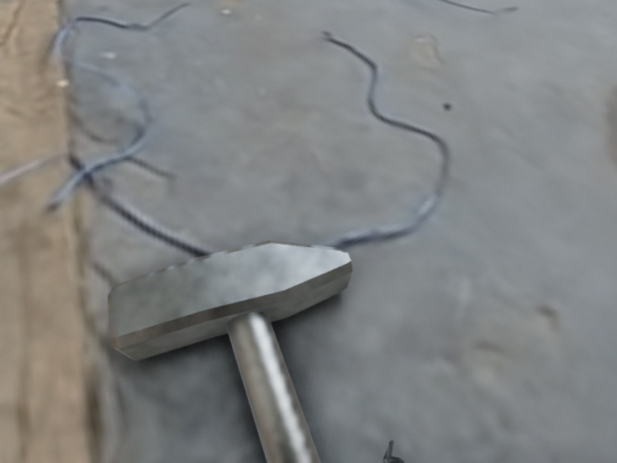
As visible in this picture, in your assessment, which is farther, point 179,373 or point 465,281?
point 465,281

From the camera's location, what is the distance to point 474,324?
159 mm

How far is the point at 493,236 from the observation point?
18.1 cm

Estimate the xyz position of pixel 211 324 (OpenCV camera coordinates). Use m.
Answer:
(-0.034, 0.033, 0.134)

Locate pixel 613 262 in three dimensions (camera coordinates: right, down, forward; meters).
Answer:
(0.140, 0.014, 0.178)

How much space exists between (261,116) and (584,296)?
17.9 cm

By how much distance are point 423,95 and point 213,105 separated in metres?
0.123

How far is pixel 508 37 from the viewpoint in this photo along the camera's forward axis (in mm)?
266

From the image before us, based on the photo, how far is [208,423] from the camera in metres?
0.135

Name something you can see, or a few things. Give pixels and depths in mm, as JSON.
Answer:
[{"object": "silver hammer", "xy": [209, 297], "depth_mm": 132}]

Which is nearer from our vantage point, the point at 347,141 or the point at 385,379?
the point at 385,379

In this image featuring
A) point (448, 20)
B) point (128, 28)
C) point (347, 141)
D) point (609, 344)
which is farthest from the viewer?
point (448, 20)

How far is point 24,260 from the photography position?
0.532 ft

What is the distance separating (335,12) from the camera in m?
0.271

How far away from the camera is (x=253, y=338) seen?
13.1cm

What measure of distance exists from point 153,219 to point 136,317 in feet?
0.200

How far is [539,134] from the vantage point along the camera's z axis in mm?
218

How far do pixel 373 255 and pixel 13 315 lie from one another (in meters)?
0.149
